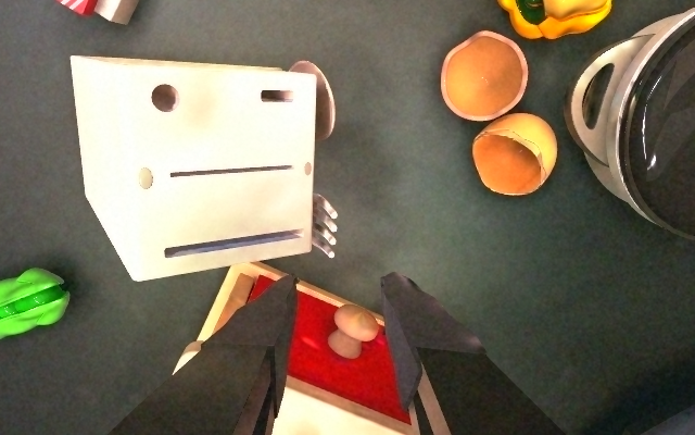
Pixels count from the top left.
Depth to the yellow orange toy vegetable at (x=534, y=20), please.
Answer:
23.8 centimeters.
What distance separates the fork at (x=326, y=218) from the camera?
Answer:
19.6 centimeters.
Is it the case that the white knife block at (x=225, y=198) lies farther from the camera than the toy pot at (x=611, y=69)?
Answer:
No.
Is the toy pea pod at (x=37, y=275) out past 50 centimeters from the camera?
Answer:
No.
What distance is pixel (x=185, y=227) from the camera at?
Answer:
15.9 centimeters.
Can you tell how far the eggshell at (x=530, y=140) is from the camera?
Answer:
23.8 centimeters.
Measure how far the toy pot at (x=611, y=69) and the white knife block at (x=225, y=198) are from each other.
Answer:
18.8 centimeters.
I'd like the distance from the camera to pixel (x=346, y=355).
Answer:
24.5 centimeters.
